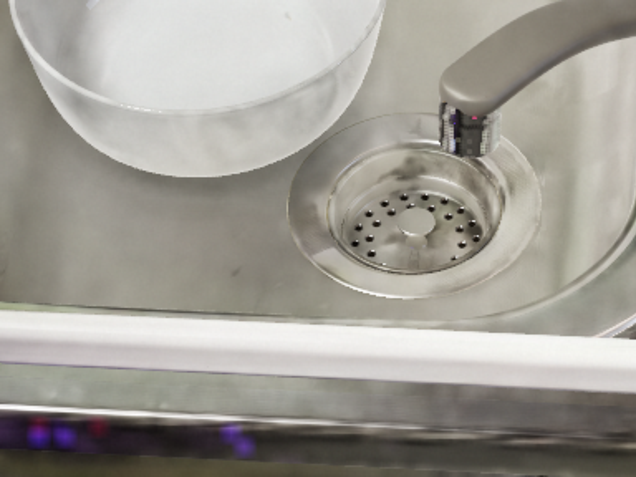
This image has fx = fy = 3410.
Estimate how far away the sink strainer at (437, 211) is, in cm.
160.6
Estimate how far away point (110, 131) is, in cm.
156.7
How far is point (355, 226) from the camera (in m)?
1.62
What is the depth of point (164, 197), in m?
1.60
